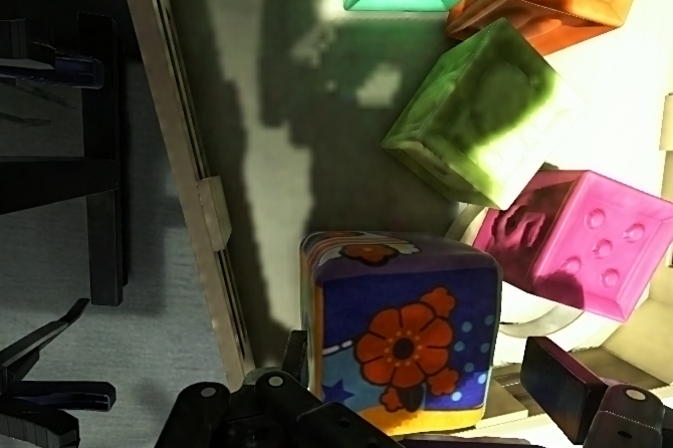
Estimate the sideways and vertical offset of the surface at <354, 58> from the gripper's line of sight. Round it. Left by 2 centimeters; up by 12 centimeters
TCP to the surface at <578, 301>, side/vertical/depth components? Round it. Right by 7 centimeters; up by 2 centimeters; forward by 1 centimeter
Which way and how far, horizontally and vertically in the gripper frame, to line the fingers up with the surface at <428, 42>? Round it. Right by 1 centimeter; up by 13 centimeters
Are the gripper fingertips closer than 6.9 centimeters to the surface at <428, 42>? Nope
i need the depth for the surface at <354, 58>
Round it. 19 centimeters
